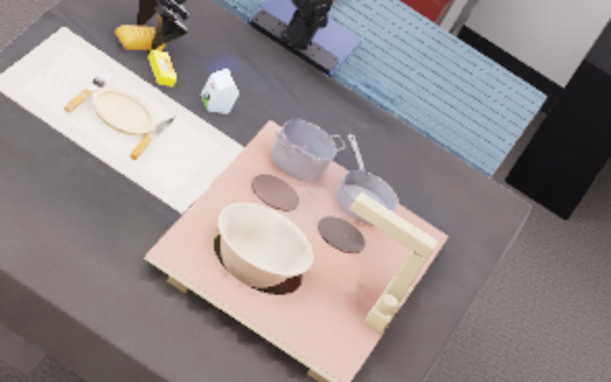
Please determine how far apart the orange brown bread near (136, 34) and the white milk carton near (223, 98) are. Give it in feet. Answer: Best guess: 0.7 ft.
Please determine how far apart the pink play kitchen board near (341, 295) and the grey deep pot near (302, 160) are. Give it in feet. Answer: Best guess: 1.1 ft.
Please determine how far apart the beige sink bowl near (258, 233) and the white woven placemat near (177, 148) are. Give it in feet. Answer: Best guess: 0.9 ft.
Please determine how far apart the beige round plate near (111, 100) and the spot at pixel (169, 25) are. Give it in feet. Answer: Best guess: 0.8 ft.
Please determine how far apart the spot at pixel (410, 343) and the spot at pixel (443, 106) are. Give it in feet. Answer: Best guess: 2.9 ft.
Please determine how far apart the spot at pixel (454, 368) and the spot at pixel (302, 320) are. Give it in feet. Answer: Best guess: 5.6 ft.
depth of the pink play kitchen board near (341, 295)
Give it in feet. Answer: The camera is 13.6 ft from the pink play kitchen board near (341, 295).
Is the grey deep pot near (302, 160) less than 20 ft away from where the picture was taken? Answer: Yes.
